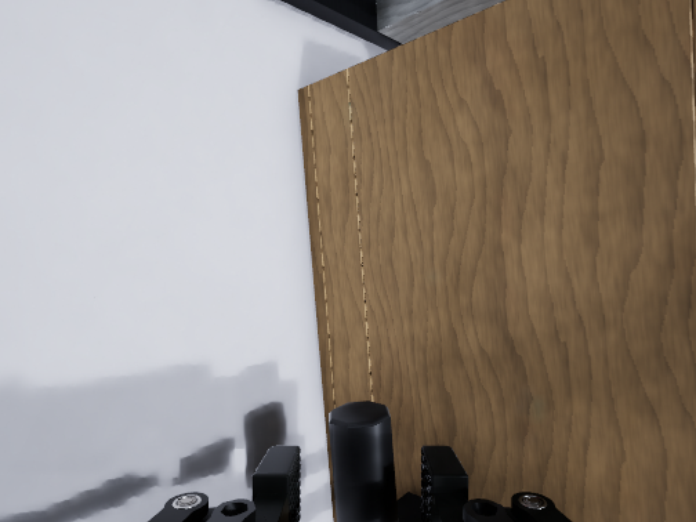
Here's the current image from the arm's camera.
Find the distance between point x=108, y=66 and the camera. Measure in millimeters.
115 millimeters.
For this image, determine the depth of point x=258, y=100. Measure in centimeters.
14.7 centimeters.
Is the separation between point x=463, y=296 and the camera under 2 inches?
No.
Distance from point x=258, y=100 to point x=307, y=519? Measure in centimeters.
14.2 centimeters.
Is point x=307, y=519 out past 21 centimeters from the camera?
No.
